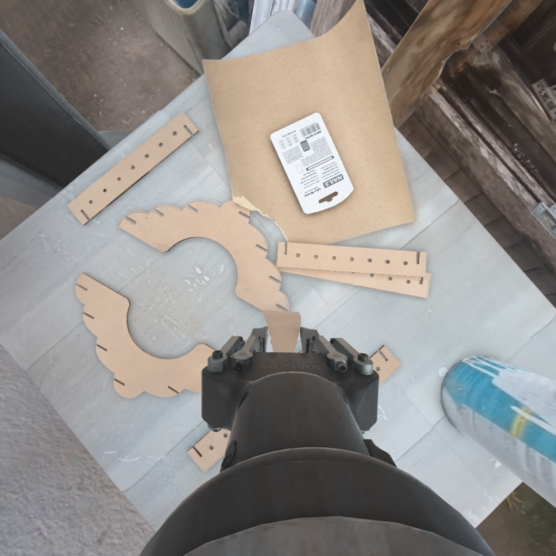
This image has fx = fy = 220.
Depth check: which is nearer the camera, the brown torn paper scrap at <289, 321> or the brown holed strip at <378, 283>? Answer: The brown torn paper scrap
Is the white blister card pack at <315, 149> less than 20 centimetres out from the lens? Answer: No
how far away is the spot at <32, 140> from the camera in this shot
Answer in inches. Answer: 14.3 inches
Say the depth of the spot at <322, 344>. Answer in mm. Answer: 137 millimetres
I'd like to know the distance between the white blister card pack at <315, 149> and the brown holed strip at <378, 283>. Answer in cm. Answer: 19.5 centimetres
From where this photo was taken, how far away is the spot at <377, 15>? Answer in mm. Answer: 464 millimetres
